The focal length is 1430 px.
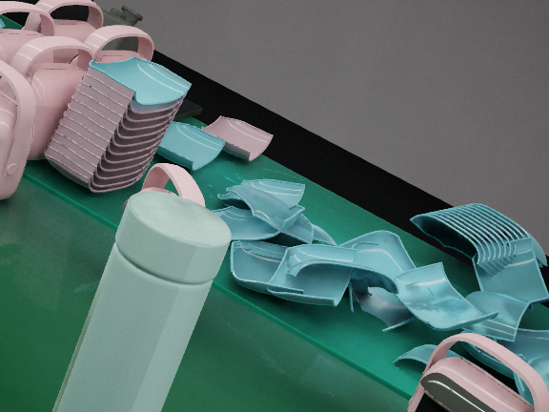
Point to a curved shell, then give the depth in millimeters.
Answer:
[128, 178], 1497 millimeters

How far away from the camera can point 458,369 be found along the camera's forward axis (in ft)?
3.847

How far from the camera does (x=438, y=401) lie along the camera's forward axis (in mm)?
1162

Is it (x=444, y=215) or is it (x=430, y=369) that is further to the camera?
(x=444, y=215)

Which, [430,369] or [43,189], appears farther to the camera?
[43,189]

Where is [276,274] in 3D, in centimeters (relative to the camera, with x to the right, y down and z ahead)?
(0.2, 6.6, 139.0)

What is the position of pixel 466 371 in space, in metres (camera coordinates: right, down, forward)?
(0.157, 0.135, 1.172)

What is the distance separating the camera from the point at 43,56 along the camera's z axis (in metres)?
1.528

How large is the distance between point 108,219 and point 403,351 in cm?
31.6

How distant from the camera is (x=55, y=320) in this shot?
3.916ft

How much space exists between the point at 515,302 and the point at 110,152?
17.47 inches

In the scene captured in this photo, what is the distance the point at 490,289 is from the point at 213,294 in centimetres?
36.0

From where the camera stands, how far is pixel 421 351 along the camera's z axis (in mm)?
1356

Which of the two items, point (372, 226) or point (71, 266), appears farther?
point (372, 226)

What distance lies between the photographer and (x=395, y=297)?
1455 mm

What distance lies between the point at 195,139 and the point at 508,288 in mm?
405

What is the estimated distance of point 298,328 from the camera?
4.411 feet

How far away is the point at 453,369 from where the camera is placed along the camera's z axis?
1.173 m
